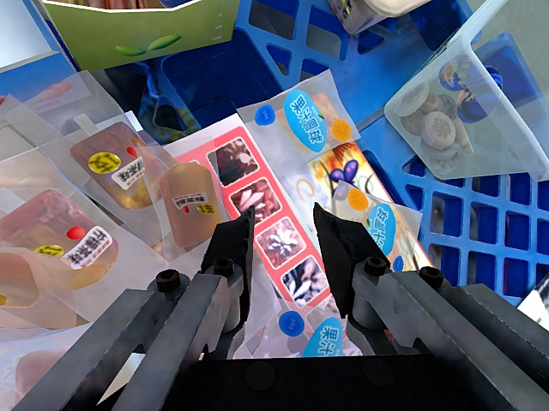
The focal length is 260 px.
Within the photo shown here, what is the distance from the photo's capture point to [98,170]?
0.160 metres

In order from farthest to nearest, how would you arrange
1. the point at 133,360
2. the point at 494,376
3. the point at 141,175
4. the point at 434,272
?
the point at 141,175 → the point at 133,360 → the point at 434,272 → the point at 494,376

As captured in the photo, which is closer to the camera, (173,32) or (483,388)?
(483,388)

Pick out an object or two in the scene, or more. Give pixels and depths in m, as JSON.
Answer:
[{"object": "green cardboard tray", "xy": [84, 29], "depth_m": 0.185}, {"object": "translucent packet", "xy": [282, 117], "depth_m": 0.250}, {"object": "jelly lolly packet", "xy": [186, 211], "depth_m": 0.171}]

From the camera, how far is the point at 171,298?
60mm

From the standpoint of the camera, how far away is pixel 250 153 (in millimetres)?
235

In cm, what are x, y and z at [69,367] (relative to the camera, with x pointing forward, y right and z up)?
(3.8, -2.9, -2.3)

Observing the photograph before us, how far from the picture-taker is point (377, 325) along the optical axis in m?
0.071

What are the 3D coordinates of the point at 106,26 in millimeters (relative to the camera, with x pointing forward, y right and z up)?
(184, -115, 123)

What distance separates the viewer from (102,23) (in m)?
0.180

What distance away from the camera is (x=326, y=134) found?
0.866 feet

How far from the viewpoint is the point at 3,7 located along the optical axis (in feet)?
0.731

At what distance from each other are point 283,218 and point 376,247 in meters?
0.151

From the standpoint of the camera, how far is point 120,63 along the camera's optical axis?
0.799 ft

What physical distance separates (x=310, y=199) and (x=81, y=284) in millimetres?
192

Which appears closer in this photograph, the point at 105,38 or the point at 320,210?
the point at 320,210

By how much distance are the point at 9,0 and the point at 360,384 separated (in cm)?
35.8

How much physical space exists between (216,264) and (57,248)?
0.410ft
